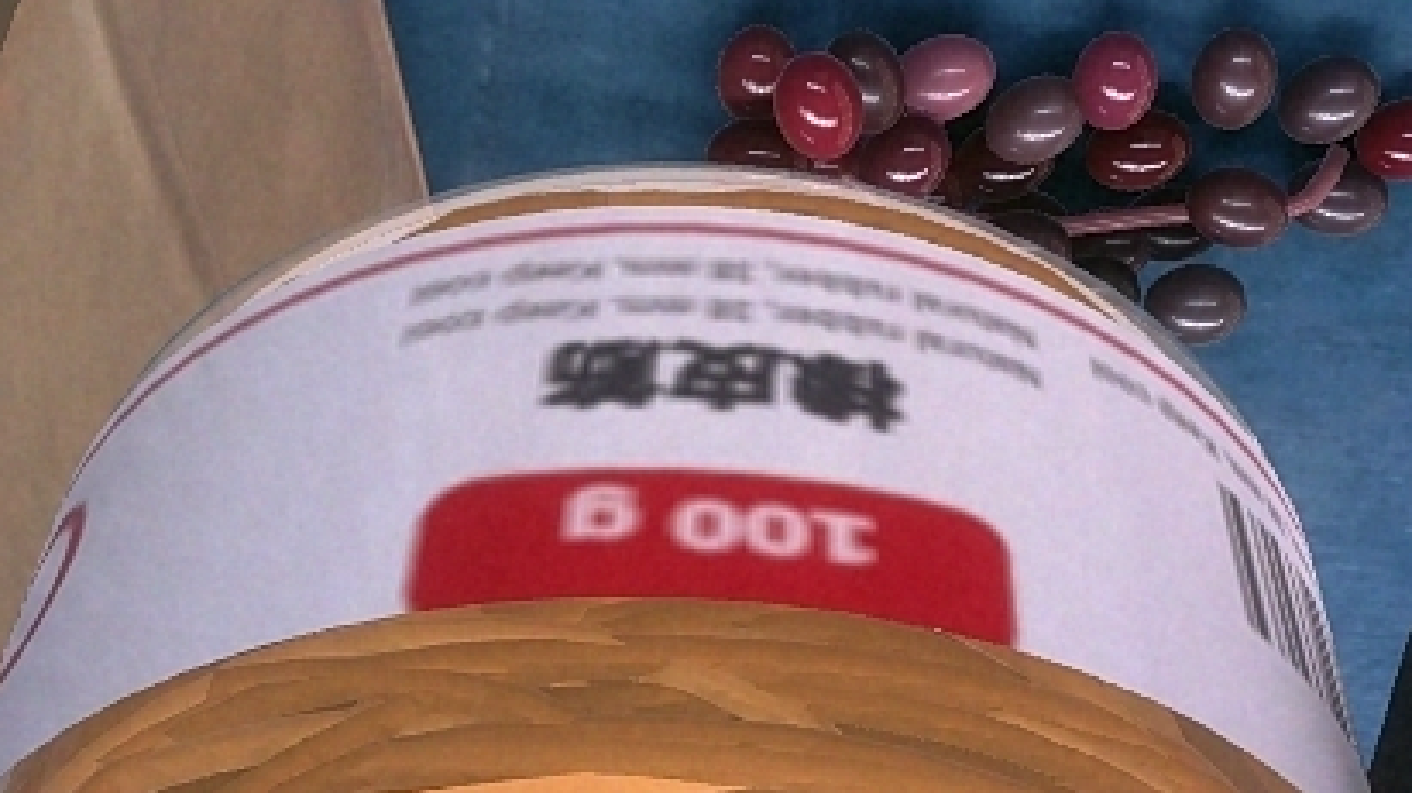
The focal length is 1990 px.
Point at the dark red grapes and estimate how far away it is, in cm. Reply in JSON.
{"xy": [936, 80], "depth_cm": 39.2}
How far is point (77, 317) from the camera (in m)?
0.260
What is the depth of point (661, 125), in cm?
42.3
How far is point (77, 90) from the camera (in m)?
0.265
